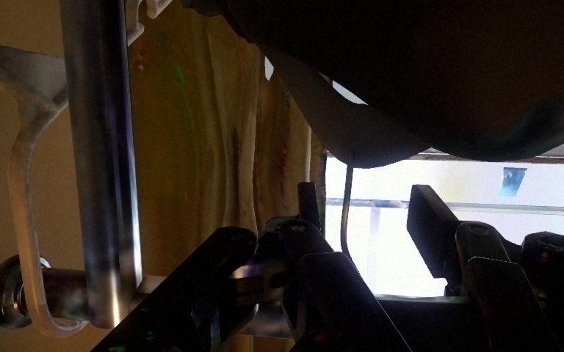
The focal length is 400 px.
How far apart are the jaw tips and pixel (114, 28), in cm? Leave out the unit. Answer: 12
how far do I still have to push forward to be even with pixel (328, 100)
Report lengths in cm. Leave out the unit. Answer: 2
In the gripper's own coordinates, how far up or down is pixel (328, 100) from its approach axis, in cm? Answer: up by 4
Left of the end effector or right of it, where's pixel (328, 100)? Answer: left
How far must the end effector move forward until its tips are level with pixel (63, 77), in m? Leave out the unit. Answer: 0.02
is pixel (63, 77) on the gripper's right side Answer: no
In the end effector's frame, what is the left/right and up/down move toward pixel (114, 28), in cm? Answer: left by 10; up by 7
